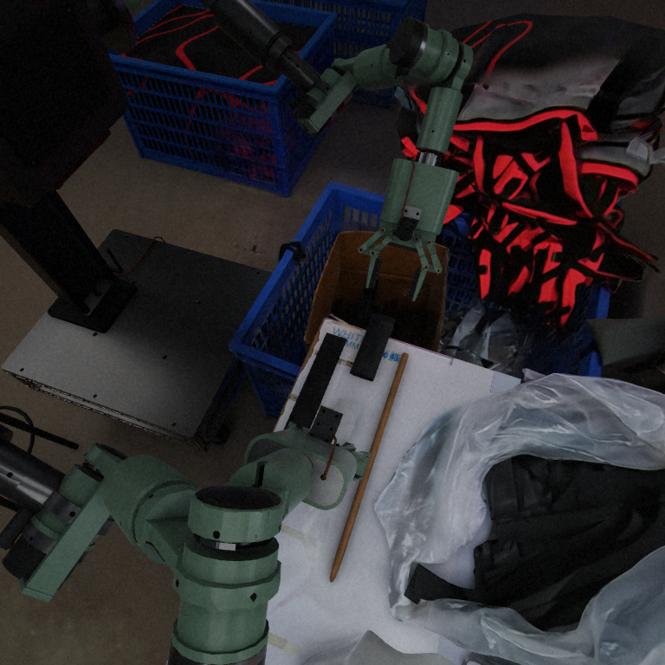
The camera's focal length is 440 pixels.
point-to-point distance the black strip at (x=317, y=391)–the black strips at (x=606, y=499) - 16 inches.
Distance (point (x=513, y=246), the blue plastic crate at (x=354, y=199)) - 19 inches.
farther one between the black strip at (x=317, y=391) and the black strips at (x=606, y=499) - The black strip.
which farther the blue plastic crate at (x=354, y=199) vs point (x=590, y=318) - The blue plastic crate at (x=354, y=199).
which nearer point (x=346, y=61) vs point (x=513, y=246) - Point (x=346, y=61).
point (x=602, y=380) distance to camera - 21 inches.
